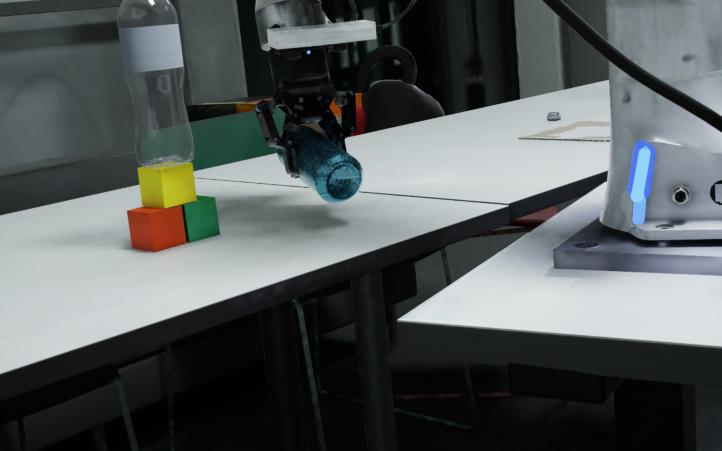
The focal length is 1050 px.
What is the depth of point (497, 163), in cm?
169.4
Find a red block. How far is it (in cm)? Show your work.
Position in the image: (157, 233)
Edge pixels: (129, 231), (183, 224)
Size in pixels = √((183 - 129)² + (231 - 224)²) = 54 px
Real size ≈ 6.8 cm
Distance = focal length × real size / size in pixels = 1050 × 6.8 / 54 = 132.2 cm
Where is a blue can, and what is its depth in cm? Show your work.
Position in the image: (313, 156)
Edge pixels: (309, 187), (337, 146)
Size in pixels = √((337 - 309)² + (187 - 146)²) = 50 px
Real size ≈ 6.4 cm
Distance = focal length × real size / size in pixels = 1050 × 6.4 / 50 = 134.4 cm
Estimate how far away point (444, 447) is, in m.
2.40
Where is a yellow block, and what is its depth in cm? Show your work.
Position in the image: (166, 184)
Edge pixels: (139, 189), (194, 182)
Size in pixels = √((194 - 139)² + (189 - 182)²) = 55 px
Real size ≈ 6.9 cm
Distance = focal length × real size / size in pixels = 1050 × 6.9 / 55 = 131.7 cm
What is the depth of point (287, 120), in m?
1.38
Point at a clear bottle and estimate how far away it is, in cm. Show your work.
Position in the image: (163, 143)
Edge pixels: (128, 86), (183, 78)
Size in pixels = √((183 - 128)² + (86 - 78)²) = 56 px
Real size ≈ 6.7 cm
Distance = focal length × real size / size in pixels = 1050 × 6.7 / 56 = 125.6 cm
